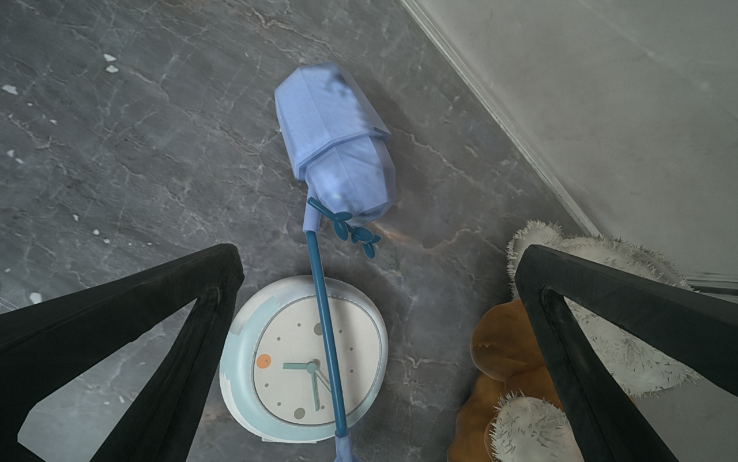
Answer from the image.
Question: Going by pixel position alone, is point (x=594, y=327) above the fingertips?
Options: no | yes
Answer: no

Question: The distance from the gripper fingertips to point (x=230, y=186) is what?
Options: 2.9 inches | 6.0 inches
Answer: 6.0 inches

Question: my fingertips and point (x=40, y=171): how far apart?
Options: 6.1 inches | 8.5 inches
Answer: 8.5 inches

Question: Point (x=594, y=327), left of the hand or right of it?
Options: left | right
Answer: right

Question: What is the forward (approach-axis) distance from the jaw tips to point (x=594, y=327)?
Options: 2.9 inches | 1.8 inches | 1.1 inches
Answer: 1.8 inches

